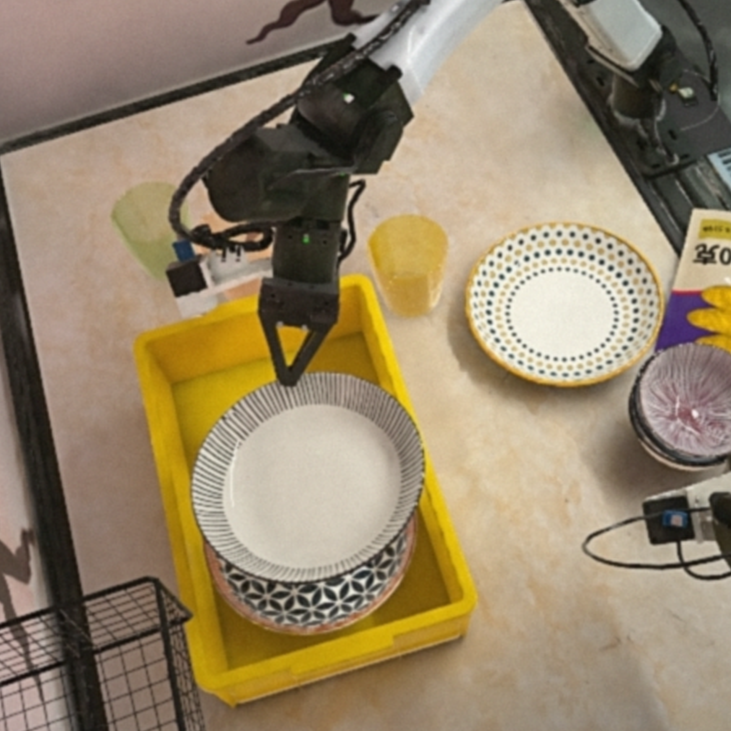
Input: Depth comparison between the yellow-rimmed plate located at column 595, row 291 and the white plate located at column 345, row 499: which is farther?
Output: yellow-rimmed plate
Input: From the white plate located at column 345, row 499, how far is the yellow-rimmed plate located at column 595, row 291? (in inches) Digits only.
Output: 15.7
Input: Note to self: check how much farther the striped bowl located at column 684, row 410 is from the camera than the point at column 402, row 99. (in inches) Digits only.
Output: 6.6
